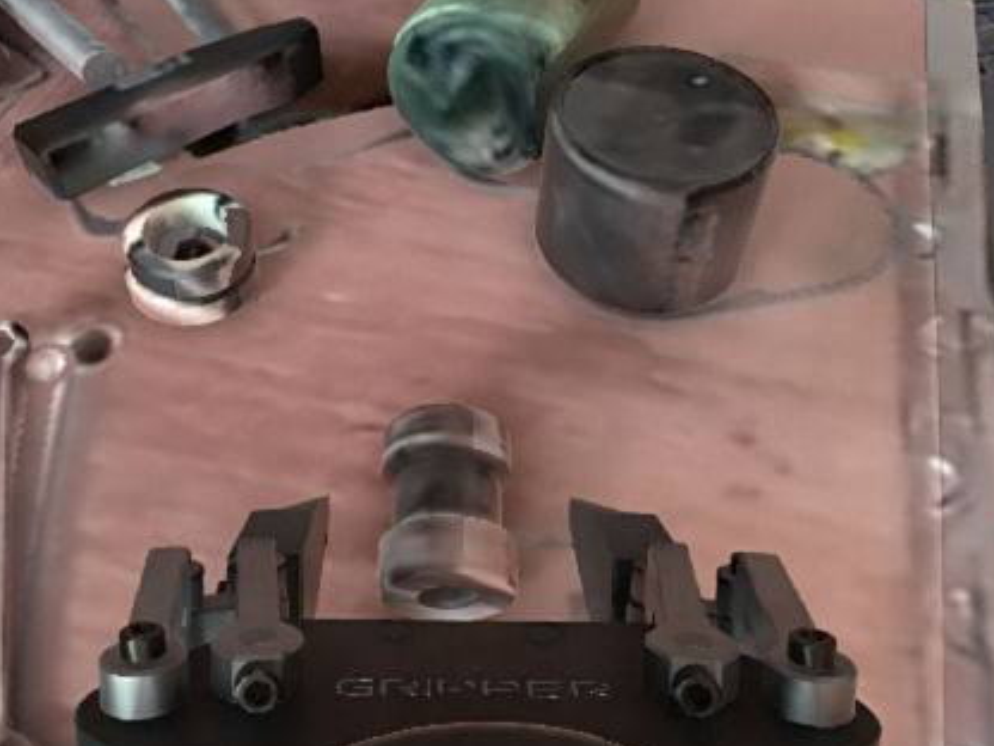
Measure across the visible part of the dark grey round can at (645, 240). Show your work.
Actual size ≈ 6.2 cm
Opposite edges: (535, 220), (742, 258)
Size in pixels = √((742 − 535)² + (258 − 220)²) = 210 px
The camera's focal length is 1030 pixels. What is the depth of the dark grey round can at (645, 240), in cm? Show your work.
Depth = focal length × actual size ÷ size in pixels = 1030 × 6.2 ÷ 210 = 30.4 cm
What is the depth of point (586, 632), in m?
0.140
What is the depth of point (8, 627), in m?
0.247
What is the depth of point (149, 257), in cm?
29.5
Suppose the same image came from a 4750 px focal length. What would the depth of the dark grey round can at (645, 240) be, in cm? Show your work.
Depth = focal length × actual size ÷ size in pixels = 4750 × 6.2 ÷ 210 = 140.2 cm
